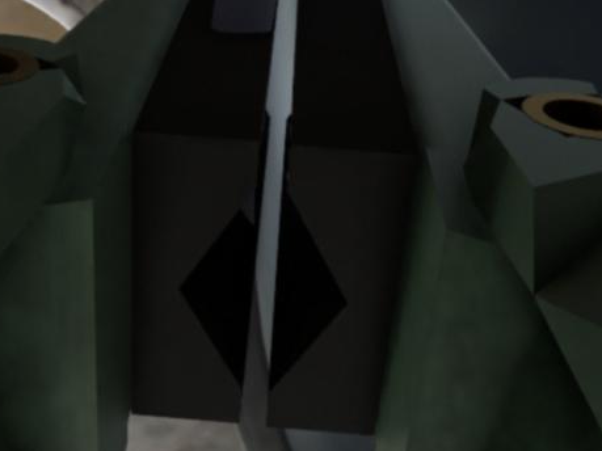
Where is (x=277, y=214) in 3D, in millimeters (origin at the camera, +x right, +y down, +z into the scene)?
(-3, -1, 123)

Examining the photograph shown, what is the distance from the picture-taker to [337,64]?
6.8 centimetres

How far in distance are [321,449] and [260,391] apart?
0.097 ft

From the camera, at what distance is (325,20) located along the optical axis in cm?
7.8

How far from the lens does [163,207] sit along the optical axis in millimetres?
57

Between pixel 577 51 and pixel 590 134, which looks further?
pixel 577 51

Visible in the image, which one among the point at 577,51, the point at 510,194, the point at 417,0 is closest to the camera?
the point at 510,194

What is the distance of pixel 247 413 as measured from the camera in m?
0.09

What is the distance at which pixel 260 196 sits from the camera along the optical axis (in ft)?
0.29

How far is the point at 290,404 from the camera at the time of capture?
6.4 centimetres

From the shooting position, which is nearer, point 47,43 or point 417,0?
point 47,43

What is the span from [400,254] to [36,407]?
0.077ft

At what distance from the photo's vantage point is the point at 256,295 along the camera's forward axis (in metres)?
0.09

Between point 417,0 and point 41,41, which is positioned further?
point 417,0

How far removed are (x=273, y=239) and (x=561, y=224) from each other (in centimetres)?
8.1

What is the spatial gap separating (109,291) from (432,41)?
0.112ft

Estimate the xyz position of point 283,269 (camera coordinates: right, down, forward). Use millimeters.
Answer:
(-1, 4, 76)

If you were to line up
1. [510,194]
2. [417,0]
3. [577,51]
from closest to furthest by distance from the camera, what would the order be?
[510,194], [417,0], [577,51]

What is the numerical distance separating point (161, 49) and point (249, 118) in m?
0.01

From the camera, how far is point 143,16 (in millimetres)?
72

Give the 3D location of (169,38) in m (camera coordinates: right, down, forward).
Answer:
(-0.010, -0.014, 0.071)

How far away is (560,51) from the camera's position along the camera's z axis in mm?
165
